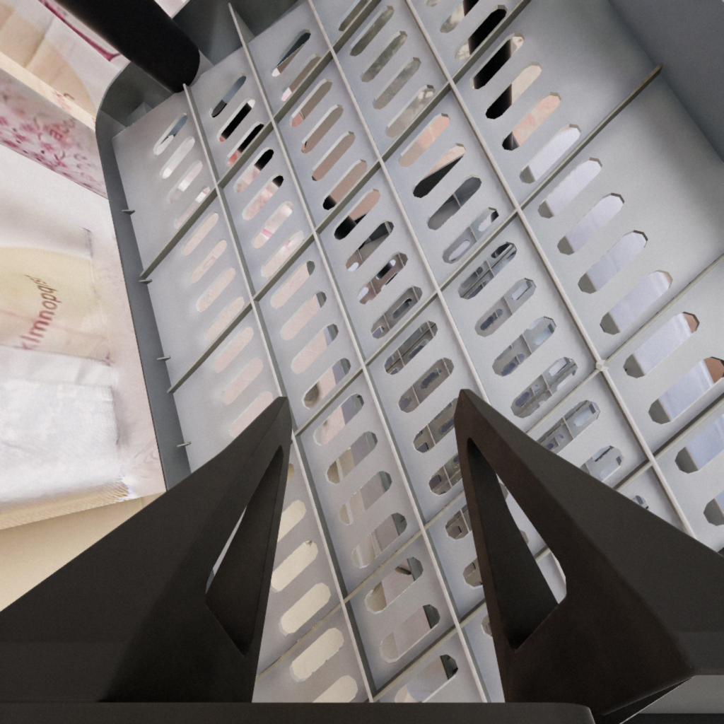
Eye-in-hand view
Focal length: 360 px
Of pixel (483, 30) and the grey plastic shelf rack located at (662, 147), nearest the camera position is the grey plastic shelf rack located at (662, 147).
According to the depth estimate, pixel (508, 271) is 149 mm from the camera.
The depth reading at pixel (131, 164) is 221 mm.
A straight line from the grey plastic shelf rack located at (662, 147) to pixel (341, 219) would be 131 mm long.
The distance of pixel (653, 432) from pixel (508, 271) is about 78 mm.
